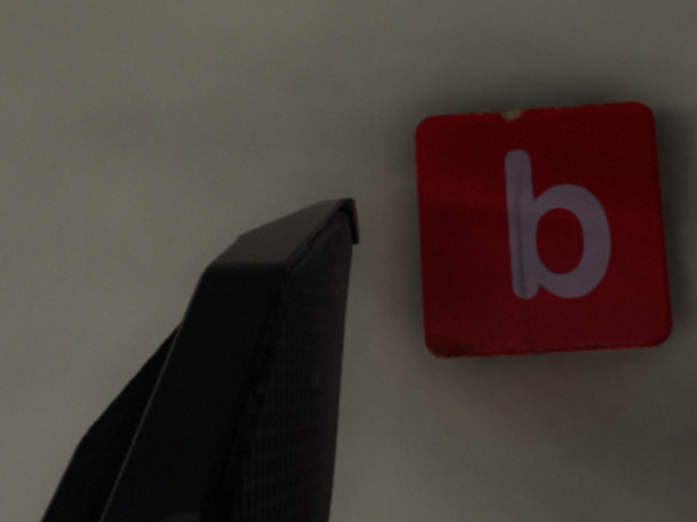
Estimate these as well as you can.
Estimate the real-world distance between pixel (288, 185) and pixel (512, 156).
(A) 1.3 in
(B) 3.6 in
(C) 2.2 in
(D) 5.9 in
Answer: (A) 1.3 in
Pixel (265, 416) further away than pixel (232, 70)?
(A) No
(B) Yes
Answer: (A) No
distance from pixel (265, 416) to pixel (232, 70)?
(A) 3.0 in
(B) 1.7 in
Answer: (A) 3.0 in
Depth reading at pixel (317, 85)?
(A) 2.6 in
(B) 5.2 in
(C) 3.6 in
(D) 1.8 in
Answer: (B) 5.2 in
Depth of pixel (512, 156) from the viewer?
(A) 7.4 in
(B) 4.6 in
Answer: (B) 4.6 in
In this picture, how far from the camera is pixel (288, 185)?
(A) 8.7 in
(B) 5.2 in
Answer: (B) 5.2 in
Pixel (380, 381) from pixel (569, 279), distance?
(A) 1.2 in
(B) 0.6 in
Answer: (A) 1.2 in
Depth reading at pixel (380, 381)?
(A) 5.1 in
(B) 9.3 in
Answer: (A) 5.1 in
